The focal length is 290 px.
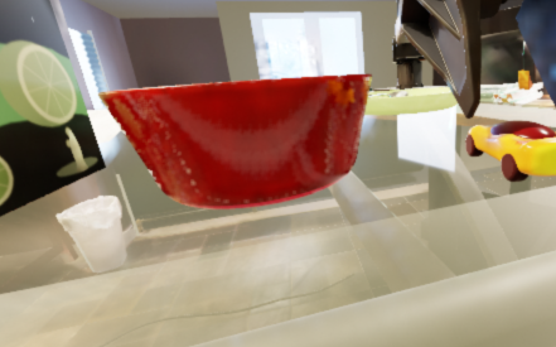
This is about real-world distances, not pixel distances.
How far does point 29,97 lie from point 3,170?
0.042 metres

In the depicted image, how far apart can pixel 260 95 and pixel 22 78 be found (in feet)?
0.487

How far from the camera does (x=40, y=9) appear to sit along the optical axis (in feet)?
0.676

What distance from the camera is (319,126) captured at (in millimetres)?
108

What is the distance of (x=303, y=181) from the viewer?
0.117 metres

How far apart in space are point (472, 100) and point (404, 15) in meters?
0.075

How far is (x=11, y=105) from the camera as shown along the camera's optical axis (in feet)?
0.586

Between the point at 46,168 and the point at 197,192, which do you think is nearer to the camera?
the point at 197,192

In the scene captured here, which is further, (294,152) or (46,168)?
(46,168)

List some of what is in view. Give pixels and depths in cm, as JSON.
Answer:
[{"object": "red bowl", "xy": [295, 150], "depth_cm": 10.9}]

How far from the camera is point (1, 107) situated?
173 mm

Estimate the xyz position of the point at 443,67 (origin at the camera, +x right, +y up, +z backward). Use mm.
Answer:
(88, 57, -135)

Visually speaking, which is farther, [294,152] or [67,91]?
[67,91]

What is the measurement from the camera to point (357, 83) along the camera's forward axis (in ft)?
0.367

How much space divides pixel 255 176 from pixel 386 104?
0.910 feet

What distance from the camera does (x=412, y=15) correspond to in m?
0.154

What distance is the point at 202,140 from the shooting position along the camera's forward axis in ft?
0.351

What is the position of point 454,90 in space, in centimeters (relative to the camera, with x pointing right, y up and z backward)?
(8.9, 4.3, -12.6)
